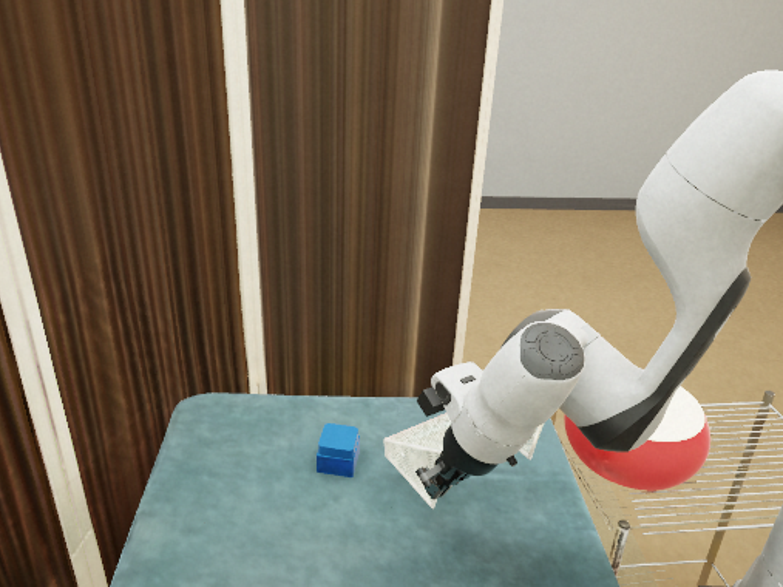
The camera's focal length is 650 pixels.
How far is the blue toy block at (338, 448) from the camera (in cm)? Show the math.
Actual size ≈ 8.3 cm
Edge pixels: (335, 475), (342, 425)
Size in pixels = √((342 - 335)² + (475 - 425)²) = 50 px
Depth = focal length · actual size / size in pixels = 650 · 8.3 / 50 = 107.9 cm
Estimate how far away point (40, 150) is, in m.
0.954
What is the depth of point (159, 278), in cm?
121.4
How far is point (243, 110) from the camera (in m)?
1.249
